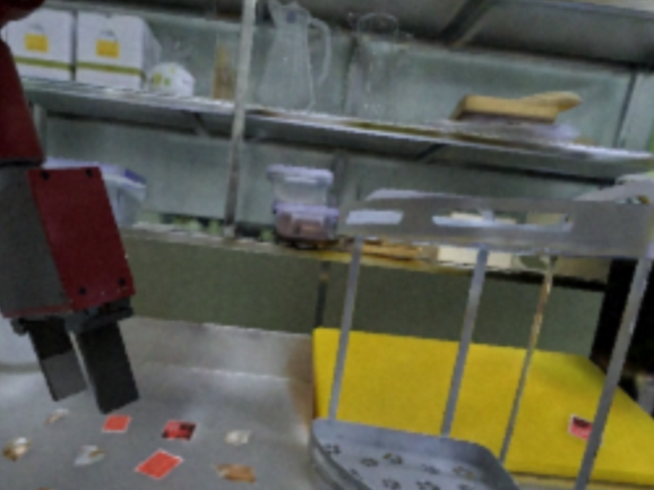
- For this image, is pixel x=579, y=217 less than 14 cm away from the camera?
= No
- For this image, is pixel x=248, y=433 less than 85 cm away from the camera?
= Yes
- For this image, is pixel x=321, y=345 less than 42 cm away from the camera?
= No
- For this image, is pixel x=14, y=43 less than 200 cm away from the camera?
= Yes
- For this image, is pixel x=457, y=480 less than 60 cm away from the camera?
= Yes
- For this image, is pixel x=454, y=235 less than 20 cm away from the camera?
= No
